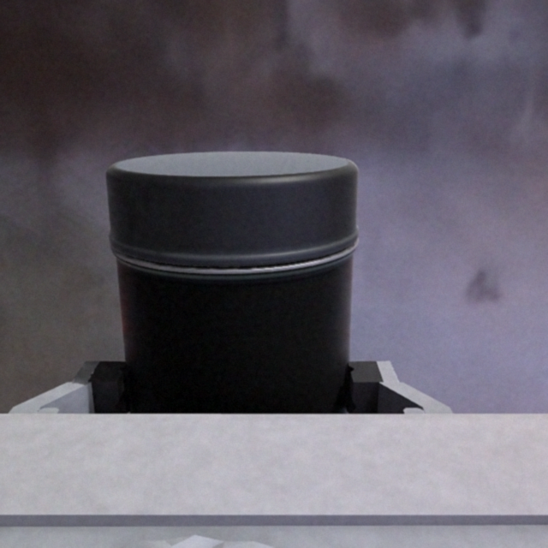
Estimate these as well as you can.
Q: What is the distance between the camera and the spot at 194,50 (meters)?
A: 0.353 meters.
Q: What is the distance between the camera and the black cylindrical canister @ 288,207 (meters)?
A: 0.157 meters.
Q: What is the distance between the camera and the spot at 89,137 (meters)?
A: 0.367 meters.
